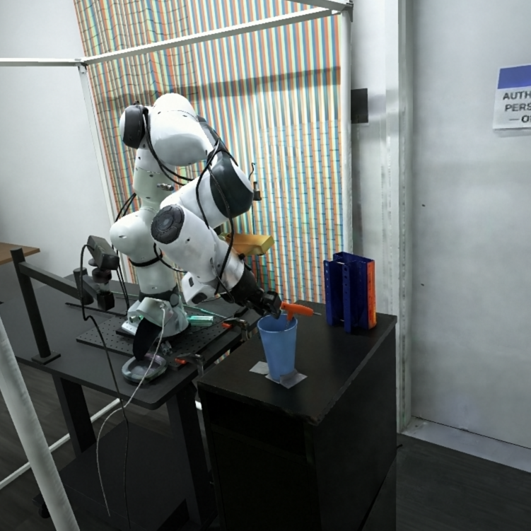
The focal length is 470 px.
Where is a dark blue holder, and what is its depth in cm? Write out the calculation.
Pixel: (341, 288)
Edges: (348, 253), (351, 331)
Span in pixels = sqrt((351 - 348)^2 + (331 - 253)^2) = 78 px
Real span ≈ 21.4 cm
Distance = focal length * real span / span in pixels = 470 * 21.4 / 78 = 128.9 cm
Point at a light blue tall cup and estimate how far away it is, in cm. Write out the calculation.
Pixel: (275, 338)
Edges: (263, 347), (295, 347)
Span in pixels = 295 - 263 = 32 px
Real span ≈ 7.1 cm
Distance = focal length * real span / span in pixels = 470 * 7.1 / 32 = 104.3 cm
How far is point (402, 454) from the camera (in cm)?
213.3
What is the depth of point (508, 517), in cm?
178.0
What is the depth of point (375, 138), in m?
1.88
